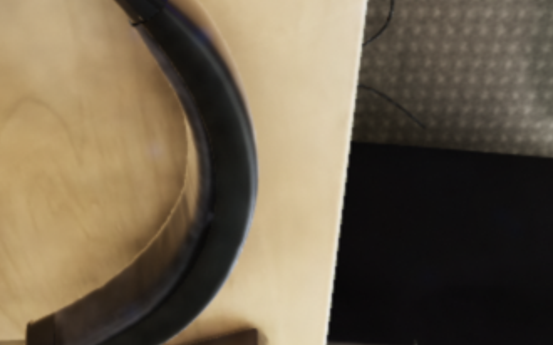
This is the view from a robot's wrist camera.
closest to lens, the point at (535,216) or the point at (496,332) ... the point at (496,332)
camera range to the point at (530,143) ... 1.189 m
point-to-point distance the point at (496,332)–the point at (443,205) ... 0.250 m
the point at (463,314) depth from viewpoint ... 0.850 m
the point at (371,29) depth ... 1.062 m
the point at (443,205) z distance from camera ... 1.033 m
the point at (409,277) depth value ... 0.894 m
